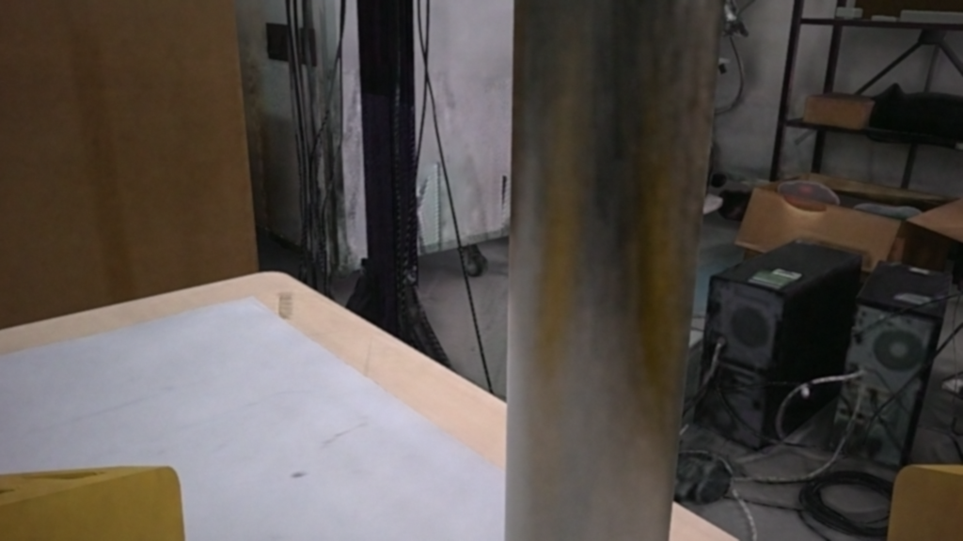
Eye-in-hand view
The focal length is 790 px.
The gripper's remaining advance to be level with point x=177, y=460 is 33.9 cm.
To grasp point x=387, y=413, the jaws have to slide left.
In the gripper's forward direction, the gap from the tips to point x=324, y=418 measures 38.7 cm.
